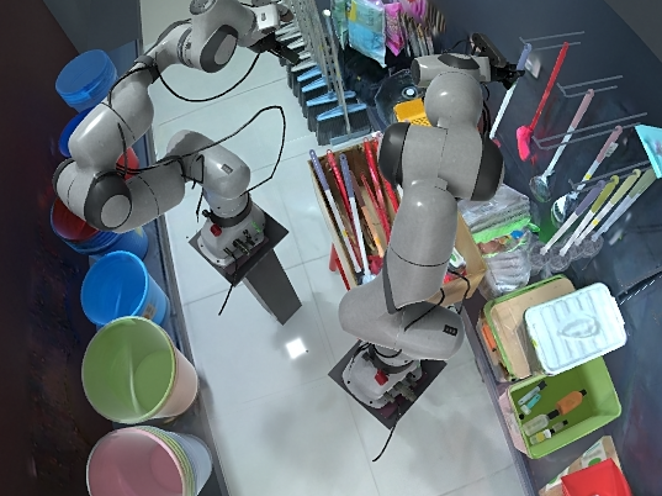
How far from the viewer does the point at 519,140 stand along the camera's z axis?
1.544 meters

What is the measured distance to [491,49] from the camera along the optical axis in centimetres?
103.2

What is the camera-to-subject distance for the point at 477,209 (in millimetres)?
1827

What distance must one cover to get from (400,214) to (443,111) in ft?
0.624

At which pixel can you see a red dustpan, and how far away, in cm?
[603, 484], 141.1 cm

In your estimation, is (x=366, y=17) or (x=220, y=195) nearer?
(x=220, y=195)

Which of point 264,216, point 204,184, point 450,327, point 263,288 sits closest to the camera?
point 450,327

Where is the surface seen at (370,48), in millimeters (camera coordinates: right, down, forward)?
(188, -938, 2002)

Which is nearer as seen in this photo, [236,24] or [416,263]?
[416,263]

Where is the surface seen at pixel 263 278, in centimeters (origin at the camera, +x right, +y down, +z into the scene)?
(-23.5, 10.4, 156.7)

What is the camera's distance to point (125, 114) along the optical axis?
774 millimetres

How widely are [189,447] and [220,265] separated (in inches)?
27.92

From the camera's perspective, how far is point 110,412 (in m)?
1.470

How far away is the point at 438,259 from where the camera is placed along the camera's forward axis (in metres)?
0.719

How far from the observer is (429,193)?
691 mm

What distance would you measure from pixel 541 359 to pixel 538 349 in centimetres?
3.3

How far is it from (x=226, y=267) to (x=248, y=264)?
68mm

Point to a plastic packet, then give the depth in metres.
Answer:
(364, 9), 1.835 metres

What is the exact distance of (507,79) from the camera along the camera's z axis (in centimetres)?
111.3
